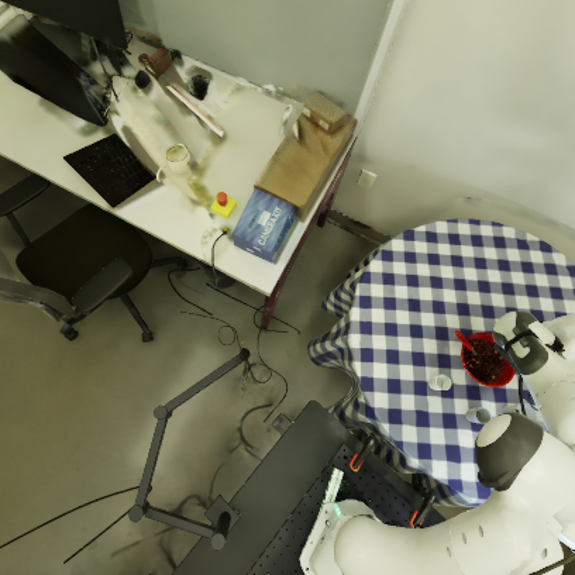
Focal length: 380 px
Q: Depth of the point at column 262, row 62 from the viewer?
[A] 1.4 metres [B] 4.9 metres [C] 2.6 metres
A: [A]
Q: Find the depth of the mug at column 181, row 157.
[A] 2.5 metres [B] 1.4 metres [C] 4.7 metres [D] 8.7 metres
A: [B]
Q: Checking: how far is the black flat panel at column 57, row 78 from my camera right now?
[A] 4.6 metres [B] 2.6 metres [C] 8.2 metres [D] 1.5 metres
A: [D]
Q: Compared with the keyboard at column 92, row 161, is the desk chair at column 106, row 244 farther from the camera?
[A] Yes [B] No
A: [A]
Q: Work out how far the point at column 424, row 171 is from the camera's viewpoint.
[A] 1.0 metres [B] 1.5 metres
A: [B]
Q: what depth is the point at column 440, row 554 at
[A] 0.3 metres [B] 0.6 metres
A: [B]
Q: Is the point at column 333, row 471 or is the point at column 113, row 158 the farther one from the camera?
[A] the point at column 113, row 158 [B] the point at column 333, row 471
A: [A]
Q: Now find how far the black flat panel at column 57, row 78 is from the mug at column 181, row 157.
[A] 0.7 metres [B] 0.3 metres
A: [A]
